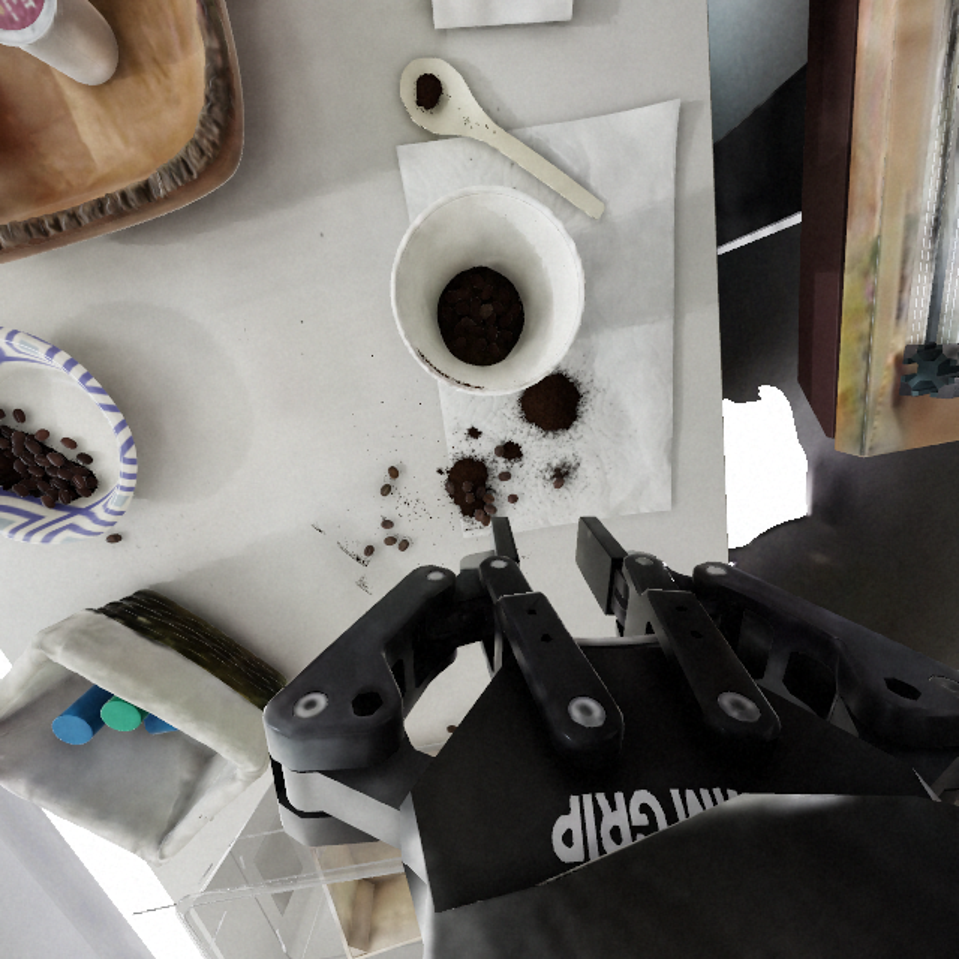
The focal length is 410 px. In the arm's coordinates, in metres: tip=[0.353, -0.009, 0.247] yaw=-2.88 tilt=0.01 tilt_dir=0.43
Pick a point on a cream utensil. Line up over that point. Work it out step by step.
Cream utensil: pixel (420, 89)
Going straight down, the gripper lands at: (504, 450)
Error right in the image ≈ -0.057 m
Error up in the image ≈ 0.228 m
Image right, in the arm's axes = (cos(yaw), sin(yaw)) = (cos(-2.88), sin(-2.88)) = (-0.966, -0.259)
Image up, in the arm's axes = (-sin(yaw), cos(yaw)) = (0.259, -0.966)
Move = error right * image right + error up * image up = -0.057 * (-0.966, -0.259) + 0.228 * (0.259, -0.966) = (0.114, -0.205) m
Target = tip + move = (0.353, -0.009) + (0.114, -0.205) = (0.467, -0.214) m
Distance to move = sqrt(0.114^2 + (-0.205)^2) = 0.235 m
Lined up before moving (within 0.02 m)? 0.235 >= 0.02, so no
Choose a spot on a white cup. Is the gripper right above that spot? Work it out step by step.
White cup: pixel (421, 273)
Going straight down, the gripper lands at: (504, 450)
Error right in the image ≈ -0.053 m
Error up in the image ≈ 0.114 m
Image right, in the arm's axes = (cos(yaw), sin(yaw)) = (cos(-2.88), sin(-2.88)) = (-0.966, -0.259)
Image up, in the arm's axes = (-sin(yaw), cos(yaw)) = (0.259, -0.966)
Move = error right * image right + error up * image up = -0.053 * (-0.966, -0.259) + 0.114 * (0.259, -0.966) = (0.081, -0.096) m
Target = tip + move = (0.353, -0.009) + (0.081, -0.096) = (0.434, -0.105) m
Distance to move = sqrt(0.081^2 + (-0.096)^2) = 0.126 m
Lined up (within 0.02 m)? 0.126 >= 0.02, so no
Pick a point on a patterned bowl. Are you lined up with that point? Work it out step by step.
Patterned bowl: pixel (62, 412)
Going straight down, the gripper lands at: (504, 450)
Error right in the image ≈ -0.331 m
Error up in the image ≈ 0.030 m
Image right, in the arm's axes = (cos(yaw), sin(yaw)) = (cos(-2.88), sin(-2.88)) = (-0.966, -0.259)
Image up, in the arm's axes = (-sin(yaw), cos(yaw)) = (0.259, -0.966)
Move = error right * image right + error up * image up = -0.331 * (-0.966, -0.259) + 0.030 * (0.259, -0.966) = (0.328, 0.057) m
Target = tip + move = (0.353, -0.009) + (0.328, 0.057) = (0.681, 0.048) m
Distance to move = sqrt(0.328^2 + 0.057^2) = 0.333 m
Lined up (within 0.02 m)? 0.333 >= 0.02, so no
